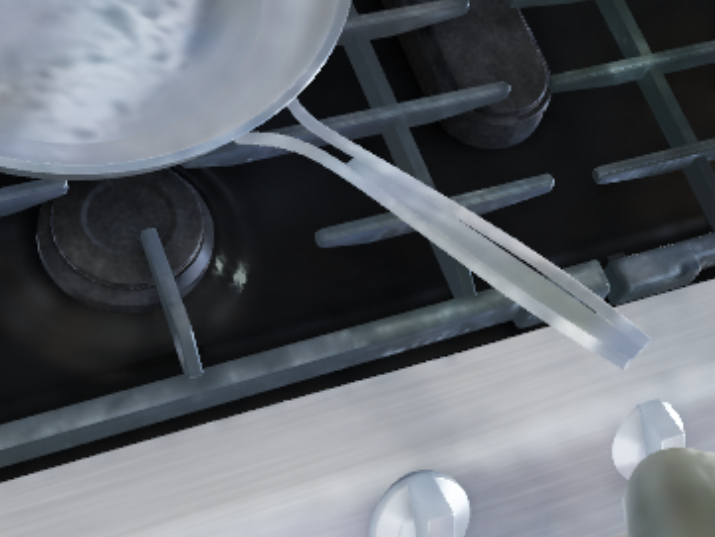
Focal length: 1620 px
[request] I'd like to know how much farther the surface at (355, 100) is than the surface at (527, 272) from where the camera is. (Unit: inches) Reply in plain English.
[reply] Looks like 8.1 inches.
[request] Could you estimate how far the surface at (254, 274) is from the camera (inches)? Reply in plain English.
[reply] About 33.1 inches from the camera.
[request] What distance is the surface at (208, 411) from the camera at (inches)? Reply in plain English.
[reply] 30.4 inches or so.
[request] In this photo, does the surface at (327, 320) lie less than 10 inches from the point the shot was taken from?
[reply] no
